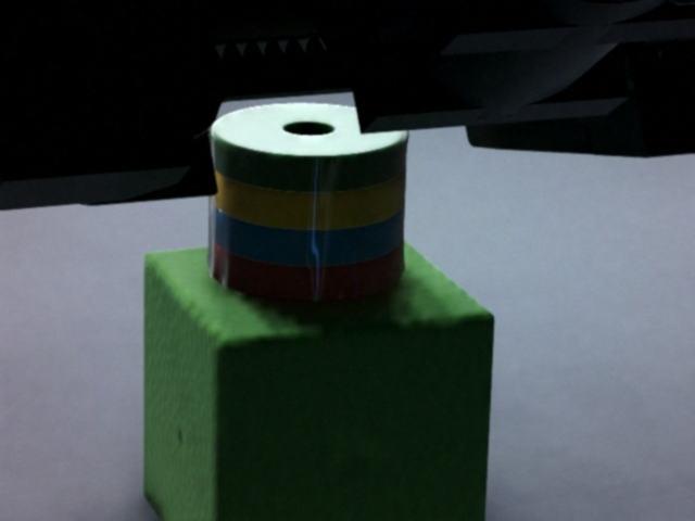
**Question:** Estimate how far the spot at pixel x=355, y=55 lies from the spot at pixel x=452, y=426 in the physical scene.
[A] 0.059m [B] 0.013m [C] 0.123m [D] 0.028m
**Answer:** C

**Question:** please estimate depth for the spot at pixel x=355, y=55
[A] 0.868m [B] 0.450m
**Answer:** B

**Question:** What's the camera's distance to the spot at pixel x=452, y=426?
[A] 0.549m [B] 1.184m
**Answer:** A

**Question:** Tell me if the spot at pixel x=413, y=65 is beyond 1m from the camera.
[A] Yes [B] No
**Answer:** B

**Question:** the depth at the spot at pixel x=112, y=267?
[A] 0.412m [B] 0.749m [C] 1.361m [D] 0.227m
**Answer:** B

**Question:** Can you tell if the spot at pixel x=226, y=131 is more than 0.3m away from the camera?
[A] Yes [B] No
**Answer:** A

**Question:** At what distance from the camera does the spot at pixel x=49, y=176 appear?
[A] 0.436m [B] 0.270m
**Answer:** A

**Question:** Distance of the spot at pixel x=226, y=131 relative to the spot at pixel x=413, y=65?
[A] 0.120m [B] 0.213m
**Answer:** A

